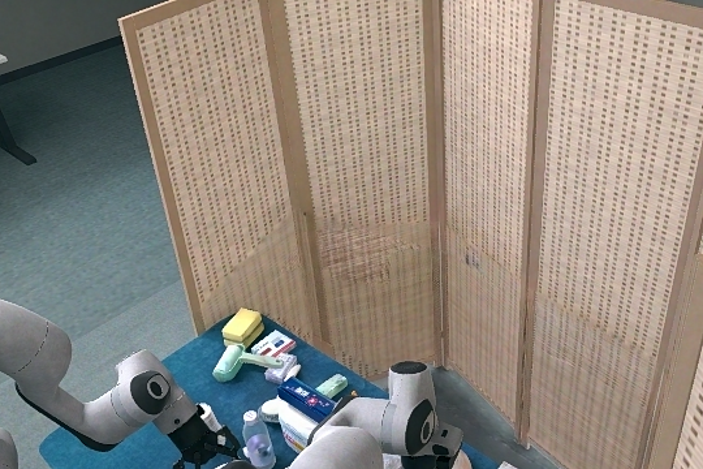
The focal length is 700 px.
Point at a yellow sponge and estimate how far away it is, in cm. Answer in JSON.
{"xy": [245, 326], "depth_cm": 202.3}
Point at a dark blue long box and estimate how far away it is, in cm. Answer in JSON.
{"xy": [309, 397], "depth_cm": 166.0}
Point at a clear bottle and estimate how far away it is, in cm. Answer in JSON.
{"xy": [255, 438], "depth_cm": 161.6}
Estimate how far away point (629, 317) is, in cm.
190.0
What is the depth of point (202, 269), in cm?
206.0
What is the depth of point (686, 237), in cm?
163.1
